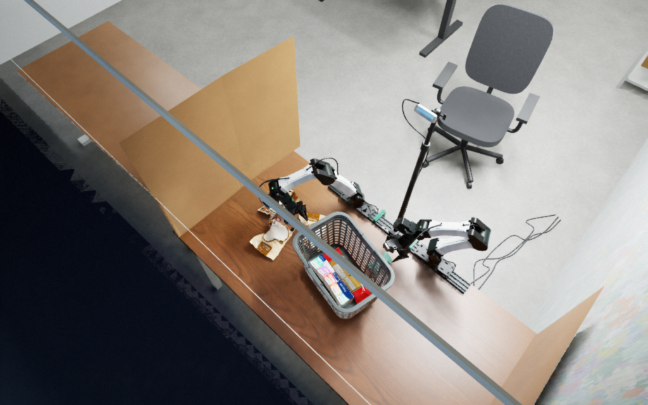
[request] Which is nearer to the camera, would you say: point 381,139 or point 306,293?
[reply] Point 306,293
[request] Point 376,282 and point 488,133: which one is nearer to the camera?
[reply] Point 376,282
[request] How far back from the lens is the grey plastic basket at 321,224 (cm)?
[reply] Around 203 cm
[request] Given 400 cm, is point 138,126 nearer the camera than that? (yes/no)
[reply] Yes
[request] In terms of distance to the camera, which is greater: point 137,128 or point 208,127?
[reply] Point 137,128
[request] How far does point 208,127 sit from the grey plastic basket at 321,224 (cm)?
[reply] Around 66 cm
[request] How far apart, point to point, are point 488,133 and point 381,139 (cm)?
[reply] Around 89 cm
